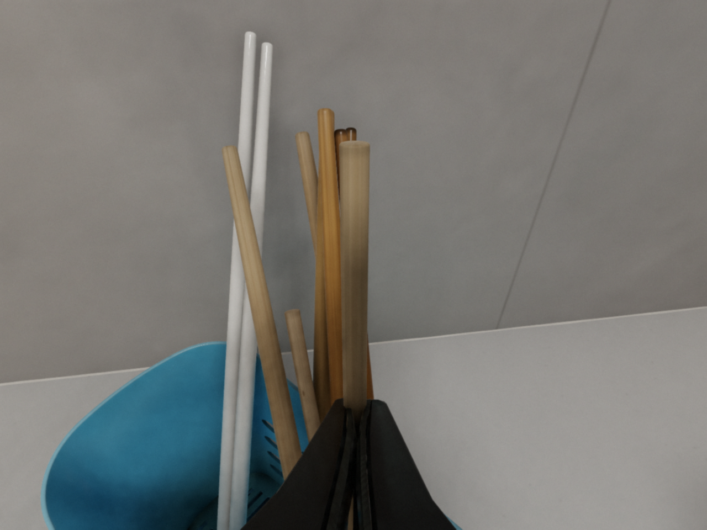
Need depth of the pale chopstick near column 262, row 331 from the camera.
0.130 m
How far does the camera sit from the plain thin chopstick near column 351, row 196?
0.068 m
Quick one: depth of the white chopstick near column 239, row 513?
0.180 m
Measure how far the plain thin chopstick near column 351, row 196 and the surface at column 242, row 470 are from each other.
0.150 m
